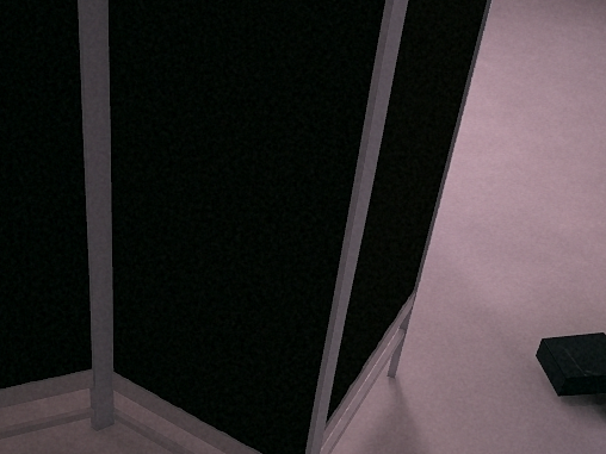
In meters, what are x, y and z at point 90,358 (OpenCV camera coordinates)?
(-0.404, 0.249, 1.447)

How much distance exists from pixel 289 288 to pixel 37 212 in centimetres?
43.2

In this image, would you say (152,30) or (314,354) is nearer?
(152,30)

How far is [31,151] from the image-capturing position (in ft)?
3.853

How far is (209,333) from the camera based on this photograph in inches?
51.11

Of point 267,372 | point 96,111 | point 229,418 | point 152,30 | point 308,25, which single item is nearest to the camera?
point 308,25

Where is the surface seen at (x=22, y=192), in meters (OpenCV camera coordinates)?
(-0.445, -0.055, 1.203)

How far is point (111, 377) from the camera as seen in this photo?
1.498 meters

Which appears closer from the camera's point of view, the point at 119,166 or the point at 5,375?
the point at 119,166

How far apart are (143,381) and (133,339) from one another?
3.85 inches

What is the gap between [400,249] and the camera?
1392 mm

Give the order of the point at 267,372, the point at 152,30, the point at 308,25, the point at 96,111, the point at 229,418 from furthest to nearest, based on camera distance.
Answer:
the point at 229,418, the point at 267,372, the point at 96,111, the point at 152,30, the point at 308,25

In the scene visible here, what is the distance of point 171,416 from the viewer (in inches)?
57.16

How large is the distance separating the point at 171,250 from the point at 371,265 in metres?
0.327

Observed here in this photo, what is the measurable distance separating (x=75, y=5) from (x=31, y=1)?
0.061 meters

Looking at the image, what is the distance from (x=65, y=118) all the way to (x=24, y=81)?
0.085 meters

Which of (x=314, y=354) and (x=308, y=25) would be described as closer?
(x=308, y=25)

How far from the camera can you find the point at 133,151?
121.0 centimetres

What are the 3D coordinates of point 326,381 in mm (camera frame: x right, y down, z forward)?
(36, 244, 1217)

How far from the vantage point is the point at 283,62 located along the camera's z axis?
3.266ft

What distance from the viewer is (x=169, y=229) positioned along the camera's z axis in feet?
4.071

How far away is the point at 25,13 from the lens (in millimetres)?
1061

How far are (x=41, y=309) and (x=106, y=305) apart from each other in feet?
0.384
